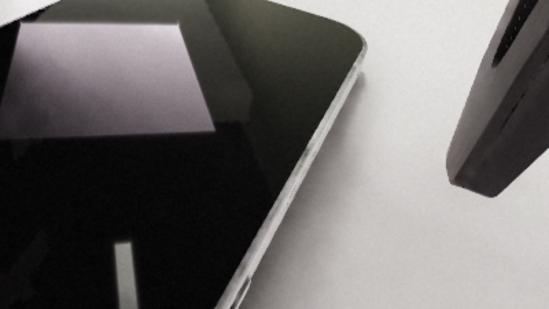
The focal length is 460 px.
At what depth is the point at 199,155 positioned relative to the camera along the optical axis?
7.1cm

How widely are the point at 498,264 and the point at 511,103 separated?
3.7 centimetres

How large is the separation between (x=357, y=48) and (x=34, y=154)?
7.5cm

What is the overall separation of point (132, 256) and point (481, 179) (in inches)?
1.71

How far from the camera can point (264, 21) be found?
11.1 centimetres

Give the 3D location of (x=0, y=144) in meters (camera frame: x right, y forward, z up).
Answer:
(-0.041, 0.063, 0.001)

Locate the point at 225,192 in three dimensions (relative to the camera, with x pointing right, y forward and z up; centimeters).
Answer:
(-0.7, 6.6, -0.5)

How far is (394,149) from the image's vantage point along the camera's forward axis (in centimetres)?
9.7

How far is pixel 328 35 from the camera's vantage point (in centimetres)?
11.2

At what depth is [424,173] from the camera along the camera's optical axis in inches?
3.65

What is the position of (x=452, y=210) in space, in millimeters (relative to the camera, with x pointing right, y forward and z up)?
(30, 87, -10)

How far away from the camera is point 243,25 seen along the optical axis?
0.353 ft

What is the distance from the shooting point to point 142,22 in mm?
100

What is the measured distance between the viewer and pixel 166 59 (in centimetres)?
9.0

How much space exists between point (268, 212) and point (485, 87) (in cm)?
3.3

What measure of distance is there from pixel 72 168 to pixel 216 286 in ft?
0.090

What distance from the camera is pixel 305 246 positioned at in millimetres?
74
